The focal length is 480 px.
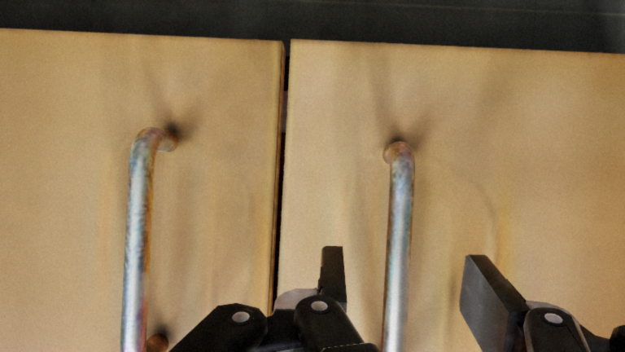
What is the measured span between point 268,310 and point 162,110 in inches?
4.27

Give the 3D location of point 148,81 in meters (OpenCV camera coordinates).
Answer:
(-0.078, -0.045, 0.230)

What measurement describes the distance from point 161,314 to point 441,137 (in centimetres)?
15.6

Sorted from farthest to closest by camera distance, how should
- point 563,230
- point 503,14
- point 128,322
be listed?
point 503,14 → point 563,230 → point 128,322

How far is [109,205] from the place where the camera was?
23.1 cm

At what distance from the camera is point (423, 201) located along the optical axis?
225 millimetres

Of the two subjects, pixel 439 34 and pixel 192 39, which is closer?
pixel 192 39

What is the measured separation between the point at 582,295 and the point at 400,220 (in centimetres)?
10.3

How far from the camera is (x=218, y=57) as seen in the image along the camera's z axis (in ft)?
0.750

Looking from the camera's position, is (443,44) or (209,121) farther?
(443,44)

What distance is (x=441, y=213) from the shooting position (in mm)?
225

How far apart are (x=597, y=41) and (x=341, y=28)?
275 millimetres

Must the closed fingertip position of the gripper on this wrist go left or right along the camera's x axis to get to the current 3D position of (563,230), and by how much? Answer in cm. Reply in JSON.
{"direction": "right", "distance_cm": 8.6}

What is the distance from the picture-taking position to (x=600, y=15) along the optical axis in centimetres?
51.7

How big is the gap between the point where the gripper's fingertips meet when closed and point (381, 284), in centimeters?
6.4

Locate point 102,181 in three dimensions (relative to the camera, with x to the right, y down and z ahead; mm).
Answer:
(-100, 3, 231)

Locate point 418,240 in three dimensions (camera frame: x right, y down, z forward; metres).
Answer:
(0.050, 0.030, 0.225)

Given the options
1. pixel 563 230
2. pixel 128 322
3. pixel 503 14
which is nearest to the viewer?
pixel 128 322

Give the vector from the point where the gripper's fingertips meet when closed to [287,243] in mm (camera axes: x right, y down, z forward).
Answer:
(-42, -2, 63)

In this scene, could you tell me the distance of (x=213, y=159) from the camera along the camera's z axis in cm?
22.9

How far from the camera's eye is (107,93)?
0.755 feet

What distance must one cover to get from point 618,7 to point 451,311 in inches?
18.17

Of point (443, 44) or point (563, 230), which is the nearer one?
point (563, 230)

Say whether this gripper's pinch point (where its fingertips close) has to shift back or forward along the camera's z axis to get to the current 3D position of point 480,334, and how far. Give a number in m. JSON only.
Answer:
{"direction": "back", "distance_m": 0.020}

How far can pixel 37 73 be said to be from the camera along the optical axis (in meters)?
0.231

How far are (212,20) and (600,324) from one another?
45.7 centimetres

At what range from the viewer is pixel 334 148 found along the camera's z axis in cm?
22.6
